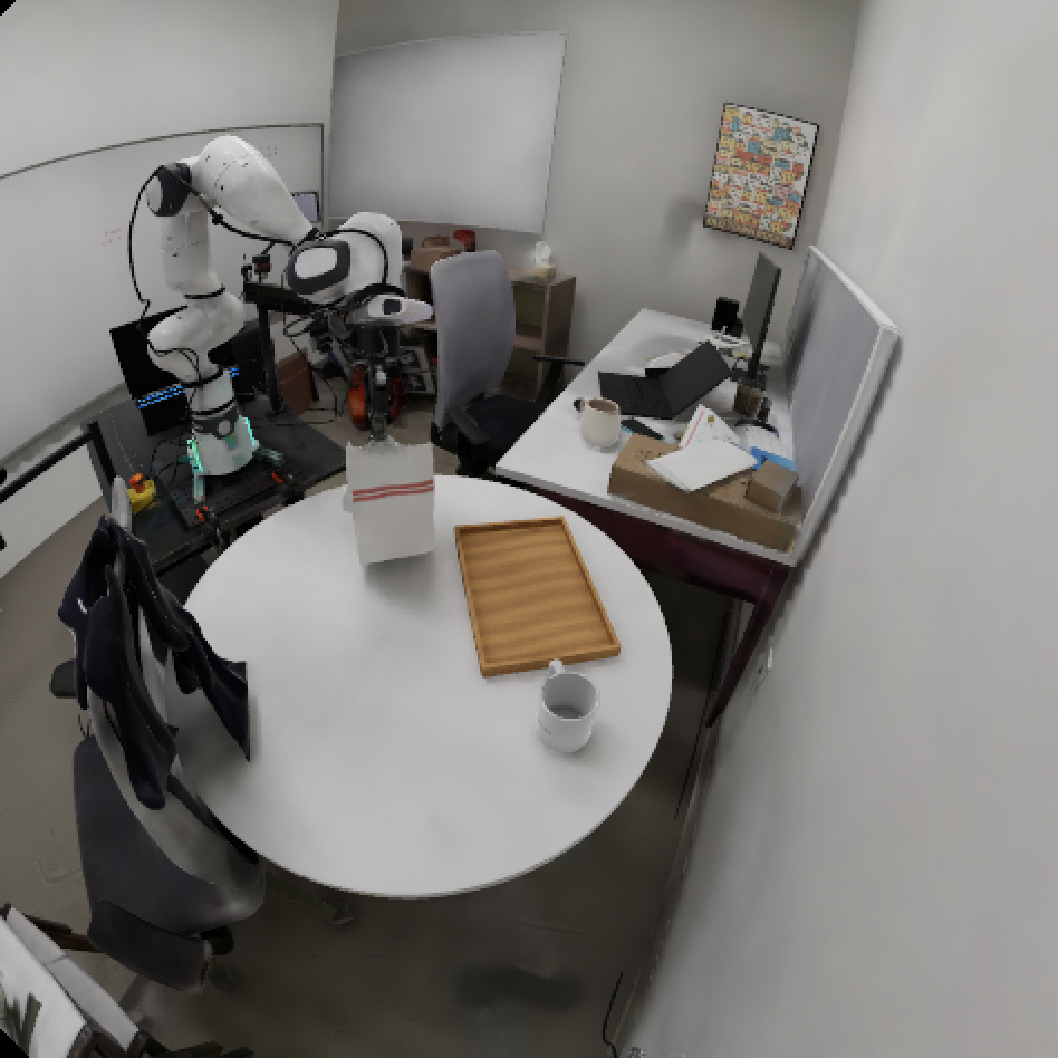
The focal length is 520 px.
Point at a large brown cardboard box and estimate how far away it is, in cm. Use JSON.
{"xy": [748, 521], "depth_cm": 111.3}
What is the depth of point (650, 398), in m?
1.660
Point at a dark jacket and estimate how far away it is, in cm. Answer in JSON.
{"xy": [101, 621], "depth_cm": 36.1}
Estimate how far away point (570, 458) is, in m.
1.330
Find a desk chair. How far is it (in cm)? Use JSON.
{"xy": [485, 324], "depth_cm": 193.3}
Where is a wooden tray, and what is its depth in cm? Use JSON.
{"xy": [512, 576], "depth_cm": 96.1}
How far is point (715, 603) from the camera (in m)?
2.014
